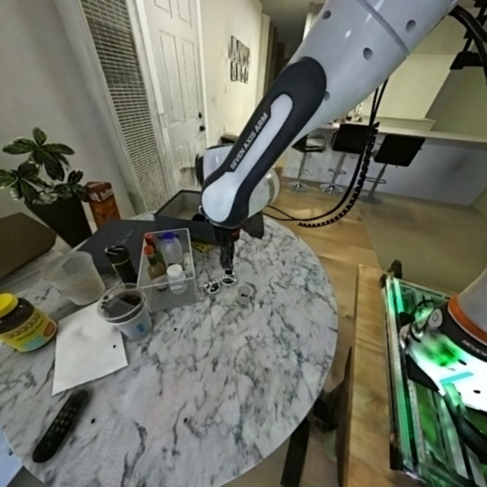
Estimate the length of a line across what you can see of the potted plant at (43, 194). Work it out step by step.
Physical span ≈ 25.1 cm
Opposite edges: (30, 211), (69, 164)
Span in pixels = √((69 − 30)² + (211 − 164)²) = 61 px
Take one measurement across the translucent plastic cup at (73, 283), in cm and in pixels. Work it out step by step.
Physical span ≈ 16.4 cm
Opposite edges: (61, 255), (82, 304)
Span in pixels = √((82 − 61)² + (304 − 255)²) = 53 px
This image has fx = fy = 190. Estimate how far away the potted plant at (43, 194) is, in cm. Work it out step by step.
Depth = focal length × physical span / span in pixels = 190 × 25.1 / 61 = 78.2 cm
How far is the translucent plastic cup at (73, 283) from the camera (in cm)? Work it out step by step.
Depth = focal length × physical span / span in pixels = 190 × 16.4 / 53 = 58.8 cm
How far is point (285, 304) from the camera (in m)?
0.625
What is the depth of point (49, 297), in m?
0.599
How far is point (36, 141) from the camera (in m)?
0.712
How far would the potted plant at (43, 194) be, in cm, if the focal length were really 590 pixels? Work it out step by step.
Depth = focal length × physical span / span in pixels = 590 × 25.1 / 61 = 242.8 cm
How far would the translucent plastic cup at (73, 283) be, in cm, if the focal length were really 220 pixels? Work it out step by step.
Depth = focal length × physical span / span in pixels = 220 × 16.4 / 53 = 68.1 cm
